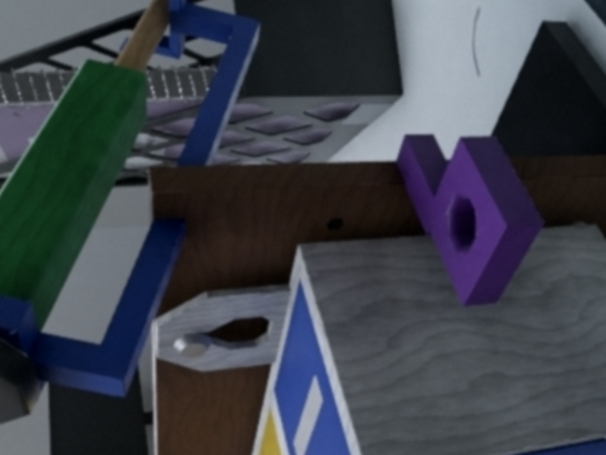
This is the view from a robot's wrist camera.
### From the camera, how far is the case at pixel (456, 395), in cm? Digits only.
18.0

### Which is closer: pixel (154, 133), pixel (283, 358)?
pixel (283, 358)

### So how far away from us is the black rack at pixel (297, 24) in this picture, in cm? Digits only.
46.3

### If I'm looking through this camera, how far away is pixel (317, 156), in cm? Digits only.
62.1

### what is distance between the black rack at pixel (297, 24) and the case at pixel (456, 395)
Report lengths in cm. Digits only.
33.4

### How much distance separates the camera from pixel (352, 404), in cm? Digits only.
17.4

### what is distance between pixel (154, 133) and pixel (596, 422)
Report lengths in cm. Digits only.
38.7

